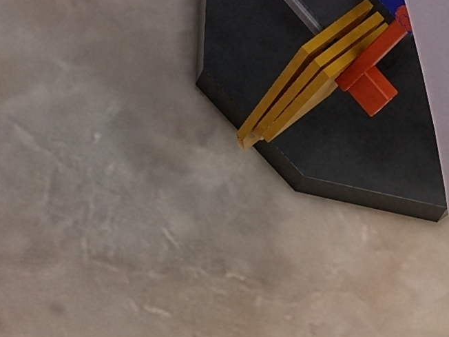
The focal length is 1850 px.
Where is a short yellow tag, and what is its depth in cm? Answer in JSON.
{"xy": [311, 92], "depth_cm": 70.0}
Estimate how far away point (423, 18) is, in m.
0.240
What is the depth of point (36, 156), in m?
0.769
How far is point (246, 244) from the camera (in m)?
0.774
